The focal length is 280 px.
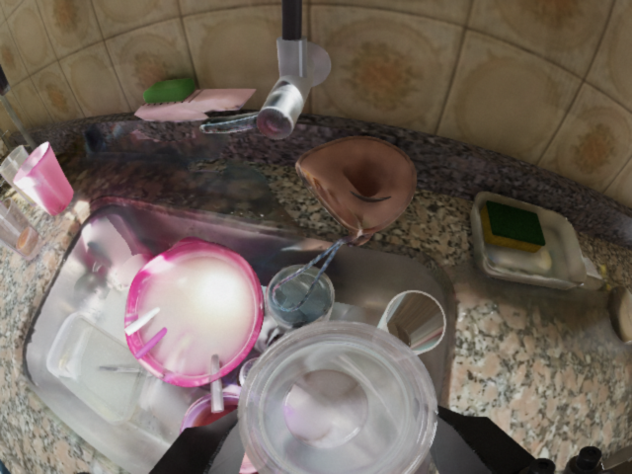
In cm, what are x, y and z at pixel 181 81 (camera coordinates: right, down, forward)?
(-16.9, -19.4, 27.9)

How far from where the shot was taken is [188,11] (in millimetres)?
213

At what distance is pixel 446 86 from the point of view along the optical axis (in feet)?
0.782

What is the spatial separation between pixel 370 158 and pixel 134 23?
34.7 centimetres

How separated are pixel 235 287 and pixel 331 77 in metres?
0.278

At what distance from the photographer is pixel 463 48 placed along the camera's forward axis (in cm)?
19.8

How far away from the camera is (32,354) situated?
0.229 m

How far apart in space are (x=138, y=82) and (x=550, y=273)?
2.031ft

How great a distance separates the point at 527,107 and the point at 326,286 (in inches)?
12.32

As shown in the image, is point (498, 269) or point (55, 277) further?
point (55, 277)

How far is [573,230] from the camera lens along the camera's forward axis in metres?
0.264

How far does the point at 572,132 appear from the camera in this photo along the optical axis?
215 millimetres

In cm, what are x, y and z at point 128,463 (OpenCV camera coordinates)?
(-20.7, 25.0, 18.1)

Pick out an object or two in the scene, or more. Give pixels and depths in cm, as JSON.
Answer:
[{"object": "clear plastic food container", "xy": [119, 392], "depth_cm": 29.5}, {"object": "sponge tray", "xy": [561, 249], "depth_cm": 27.8}, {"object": "pink basin", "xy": [208, 311], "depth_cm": 32.3}, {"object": "clear jar", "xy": [311, 388], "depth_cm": 18.9}, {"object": "pink tumbler", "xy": [45, 179], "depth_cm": 27.0}, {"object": "small clear container", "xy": [18, 240], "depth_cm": 23.7}]

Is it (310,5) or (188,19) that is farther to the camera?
(188,19)

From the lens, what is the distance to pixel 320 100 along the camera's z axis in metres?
0.293

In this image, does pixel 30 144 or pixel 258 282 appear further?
pixel 30 144

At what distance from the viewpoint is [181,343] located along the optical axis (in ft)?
0.976
